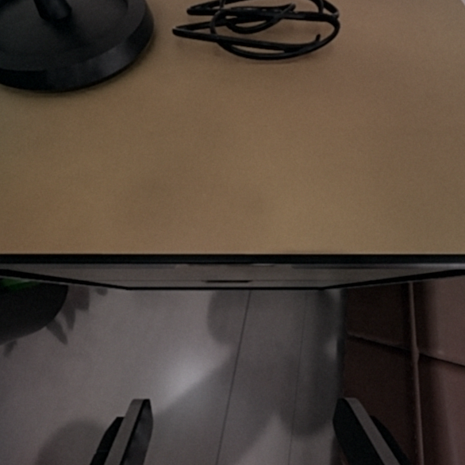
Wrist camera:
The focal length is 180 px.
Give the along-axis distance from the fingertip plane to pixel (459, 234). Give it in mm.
49 mm
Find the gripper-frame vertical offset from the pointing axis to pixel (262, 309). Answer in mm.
Down 197 mm
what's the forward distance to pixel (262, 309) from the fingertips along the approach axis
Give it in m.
0.327 m
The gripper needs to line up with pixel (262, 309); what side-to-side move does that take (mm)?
Right 90 mm
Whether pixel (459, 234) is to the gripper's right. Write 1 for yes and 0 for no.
1
